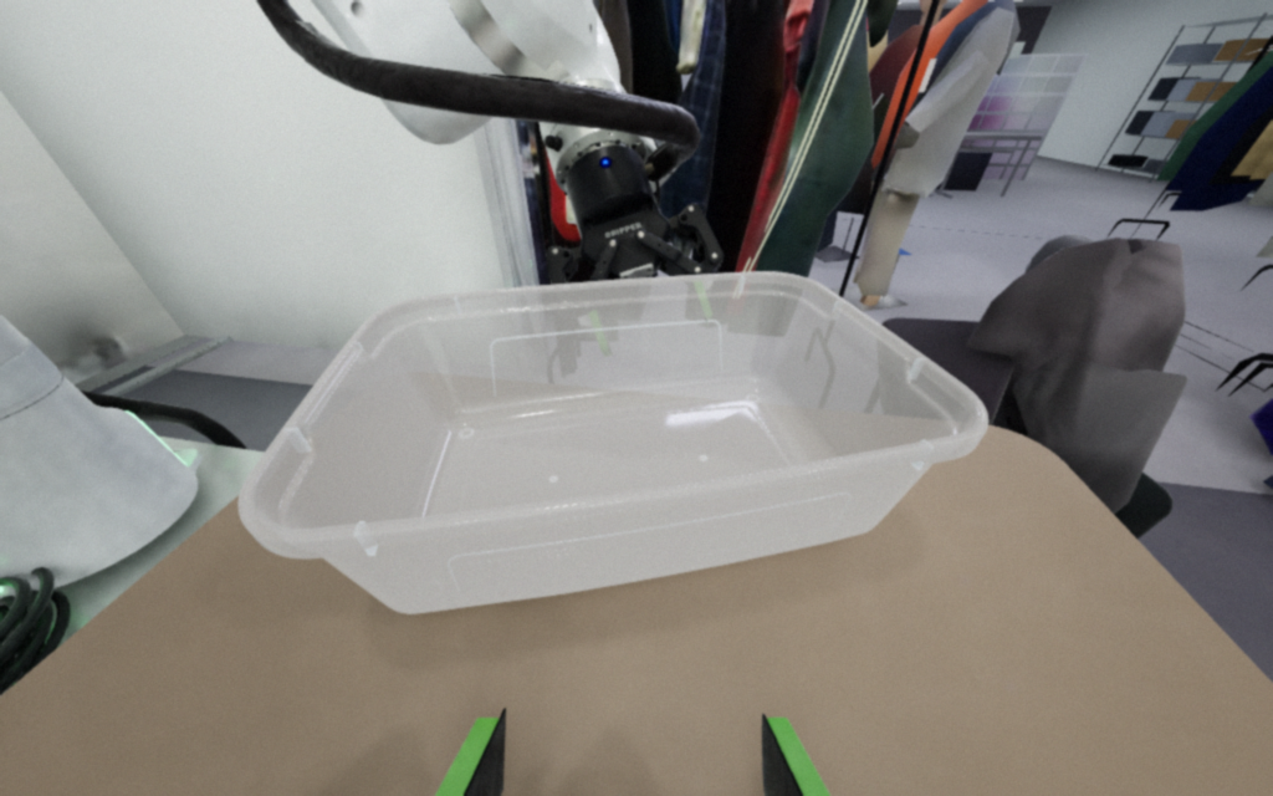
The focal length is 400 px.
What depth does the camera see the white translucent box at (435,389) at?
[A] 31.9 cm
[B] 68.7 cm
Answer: A
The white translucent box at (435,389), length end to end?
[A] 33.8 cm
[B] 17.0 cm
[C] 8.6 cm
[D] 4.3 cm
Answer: A
